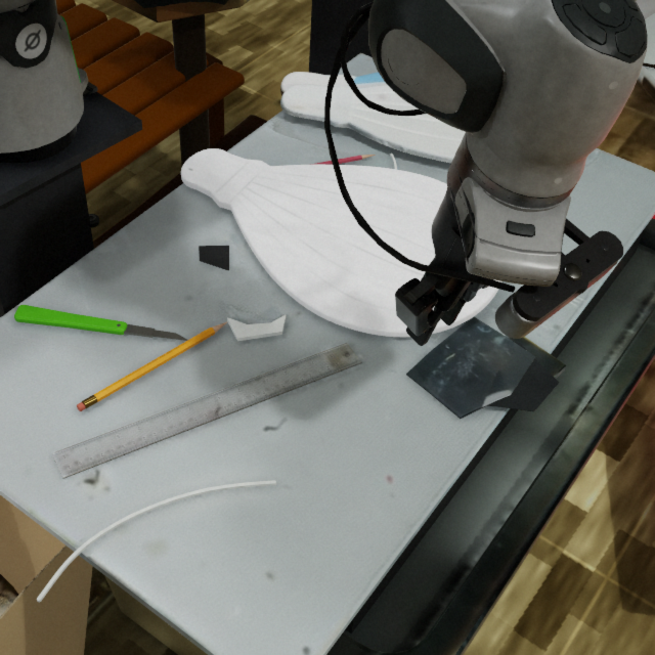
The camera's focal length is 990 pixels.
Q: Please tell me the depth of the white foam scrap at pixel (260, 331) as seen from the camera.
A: 100.9 cm
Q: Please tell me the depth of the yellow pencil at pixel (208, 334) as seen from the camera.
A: 100.0 cm
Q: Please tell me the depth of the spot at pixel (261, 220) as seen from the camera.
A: 111.5 cm
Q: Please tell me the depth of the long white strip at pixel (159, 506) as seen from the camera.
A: 86.2 cm
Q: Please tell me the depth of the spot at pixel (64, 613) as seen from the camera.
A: 102.6 cm
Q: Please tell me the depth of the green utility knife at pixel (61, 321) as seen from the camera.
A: 99.9 cm
